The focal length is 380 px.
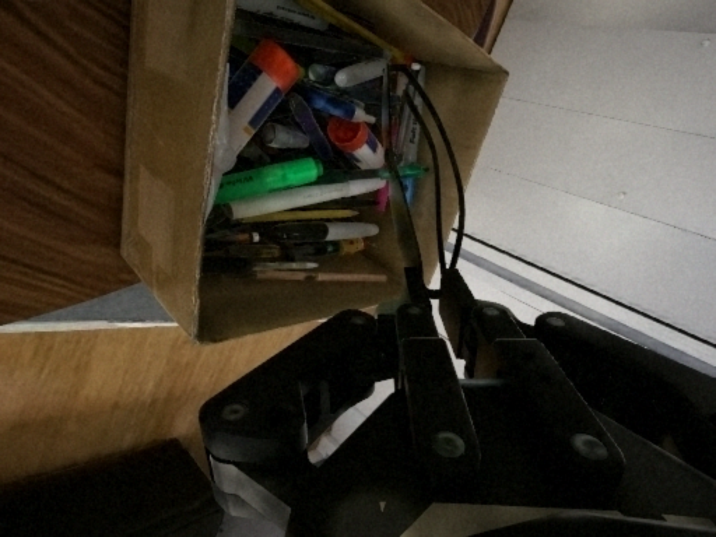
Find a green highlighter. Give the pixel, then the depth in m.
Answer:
[297, 169], 0.264 m

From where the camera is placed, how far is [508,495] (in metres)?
0.068

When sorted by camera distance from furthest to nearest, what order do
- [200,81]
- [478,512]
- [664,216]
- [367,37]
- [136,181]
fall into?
[664,216], [367,37], [136,181], [200,81], [478,512]

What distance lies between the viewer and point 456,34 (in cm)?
24.0

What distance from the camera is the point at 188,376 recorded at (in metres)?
1.619

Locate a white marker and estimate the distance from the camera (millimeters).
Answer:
[242,206], 255 millimeters

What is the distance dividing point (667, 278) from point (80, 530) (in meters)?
2.368

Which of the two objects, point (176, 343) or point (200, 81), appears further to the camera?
point (176, 343)

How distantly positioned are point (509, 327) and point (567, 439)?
4.6cm

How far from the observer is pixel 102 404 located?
1.392 m

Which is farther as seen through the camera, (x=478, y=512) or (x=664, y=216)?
(x=664, y=216)

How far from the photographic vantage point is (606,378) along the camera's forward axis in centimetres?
11.2

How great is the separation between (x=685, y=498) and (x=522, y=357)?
3.7 cm

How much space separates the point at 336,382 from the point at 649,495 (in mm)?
83

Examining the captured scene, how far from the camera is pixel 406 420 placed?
85mm

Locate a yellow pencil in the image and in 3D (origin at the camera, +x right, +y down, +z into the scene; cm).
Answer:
(350,213), at (-0.7, -4.8, 33.5)

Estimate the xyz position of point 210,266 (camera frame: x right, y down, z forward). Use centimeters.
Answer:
(-9.5, -0.1, 24.9)

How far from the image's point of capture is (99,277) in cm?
26.5

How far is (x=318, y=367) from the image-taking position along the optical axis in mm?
101

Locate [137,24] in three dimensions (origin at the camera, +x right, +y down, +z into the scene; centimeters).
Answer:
(-11.8, -13.1, 20.6)
